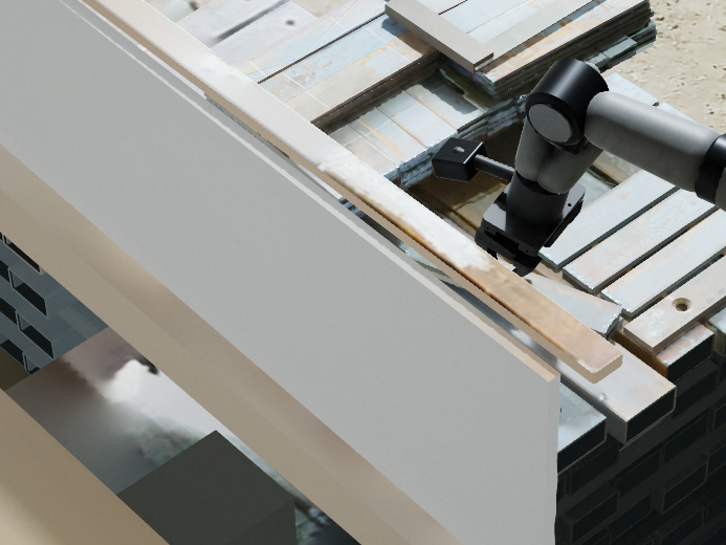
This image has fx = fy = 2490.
Query: Hey, which is nearer the camera, point (67, 192) or point (430, 365)? Answer in a sentence.
Result: Point (430, 365) is the nearer one.
Query: Is the large beam at pixel (170, 150) at less than 100 centimetres from the camera? Write 1 for yes and 0 for no.
Result: 0
Query: What's the range from the camera to point (694, 240)? Answer in a sentence.
Result: Its depth is about 260 centimetres.
